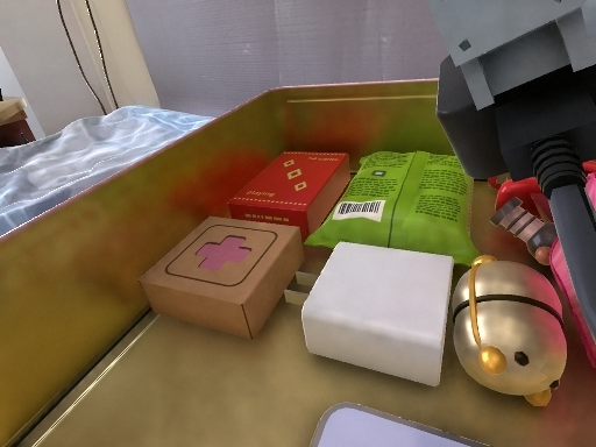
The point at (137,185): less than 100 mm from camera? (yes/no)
No.
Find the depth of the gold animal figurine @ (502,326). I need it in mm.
Around 113 mm.
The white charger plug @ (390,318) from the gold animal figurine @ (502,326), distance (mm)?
Around 34 mm.
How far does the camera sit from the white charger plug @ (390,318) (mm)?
Around 125 mm.
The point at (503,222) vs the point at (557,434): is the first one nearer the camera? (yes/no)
No.
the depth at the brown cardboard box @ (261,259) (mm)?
Around 171 mm.
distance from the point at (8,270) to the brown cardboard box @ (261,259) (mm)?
Around 95 mm.
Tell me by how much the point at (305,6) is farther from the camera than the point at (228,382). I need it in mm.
Around 229 mm.
